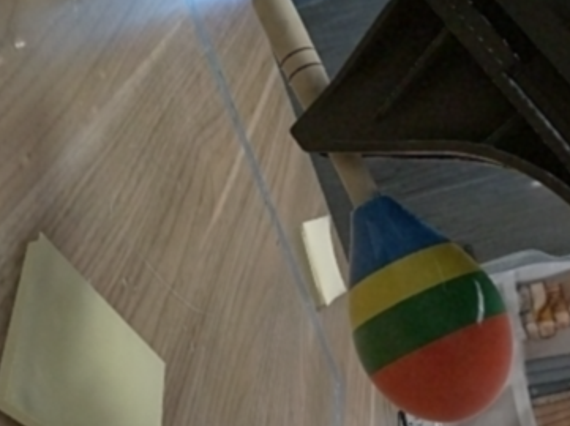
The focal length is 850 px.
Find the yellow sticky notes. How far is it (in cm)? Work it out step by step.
Pixel: (315, 262)
Endpoints: (310, 220), (332, 299)
Size in the image = √((332 − 310)² + (299 − 220)²) = 82 px
True size ≈ 7.6 cm
Depth = focal length × true size ÷ size in the image = 850 × 7.6 ÷ 82 = 78.8 cm
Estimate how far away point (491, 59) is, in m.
0.28
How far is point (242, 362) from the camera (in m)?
0.53
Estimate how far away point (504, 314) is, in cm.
30.6
